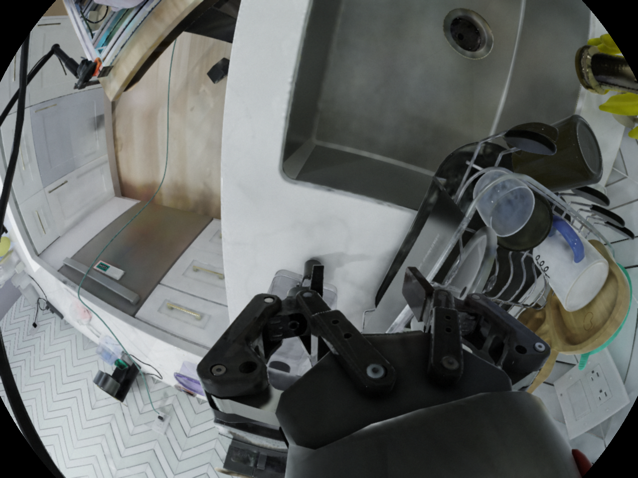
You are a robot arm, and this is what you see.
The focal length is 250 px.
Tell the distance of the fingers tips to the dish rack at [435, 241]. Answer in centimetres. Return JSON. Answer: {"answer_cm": 9.3}
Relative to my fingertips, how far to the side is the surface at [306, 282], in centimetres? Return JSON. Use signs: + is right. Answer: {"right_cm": -5.0}
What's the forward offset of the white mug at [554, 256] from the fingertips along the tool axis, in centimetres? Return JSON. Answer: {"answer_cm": 4.1}
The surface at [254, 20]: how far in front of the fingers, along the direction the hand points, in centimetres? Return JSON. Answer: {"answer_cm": 10.9}
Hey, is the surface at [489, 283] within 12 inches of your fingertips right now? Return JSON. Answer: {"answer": true}
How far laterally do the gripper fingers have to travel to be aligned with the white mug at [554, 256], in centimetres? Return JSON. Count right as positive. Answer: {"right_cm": 25.8}
